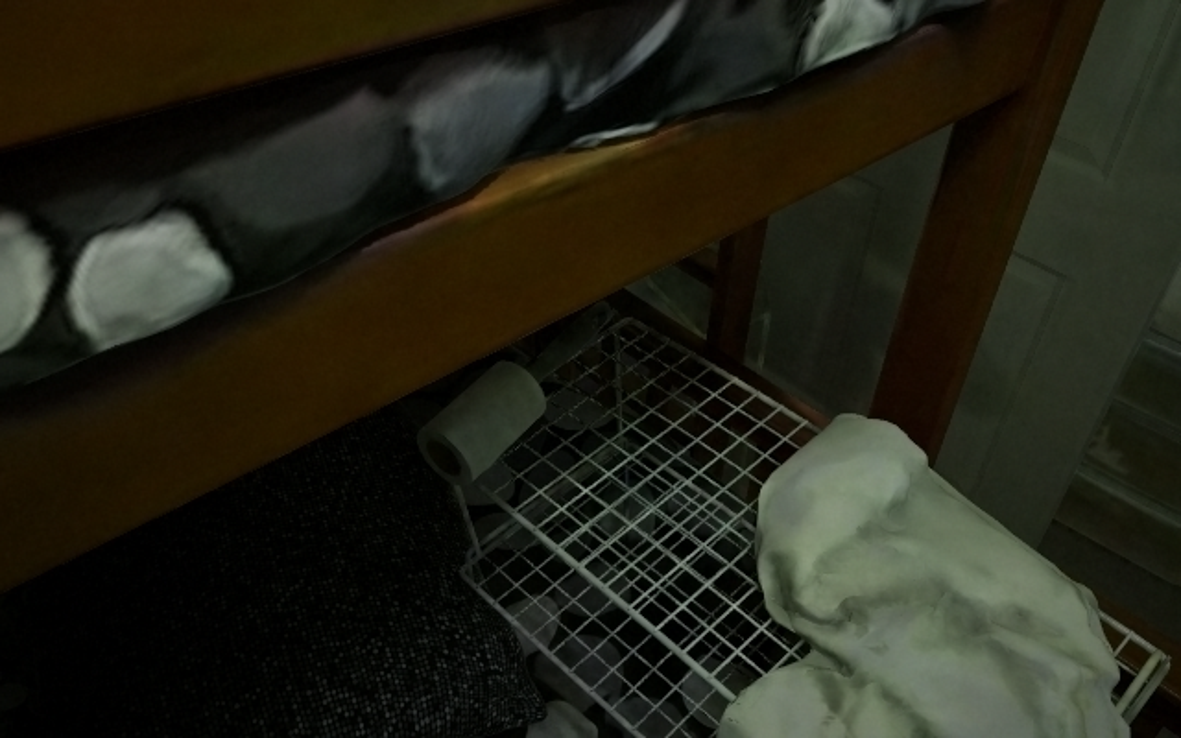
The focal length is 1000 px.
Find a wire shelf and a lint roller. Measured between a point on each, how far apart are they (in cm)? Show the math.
Wire shelf: at (572, 561), depth ≈ 78.7 cm
Lint roller: at (449, 449), depth ≈ 82.0 cm
Offset across the image ≈ 13.4 cm
Depth offset = 82.0 − 78.7 = 3.3 cm
Distance = √(offset across the image² + depth offset²) = √(13.4² + 3.3²) = 13.8 cm
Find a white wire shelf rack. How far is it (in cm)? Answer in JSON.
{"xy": [574, 678], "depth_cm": 92.5}
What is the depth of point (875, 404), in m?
1.092
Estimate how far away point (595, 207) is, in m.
0.522
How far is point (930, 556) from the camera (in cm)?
70.1
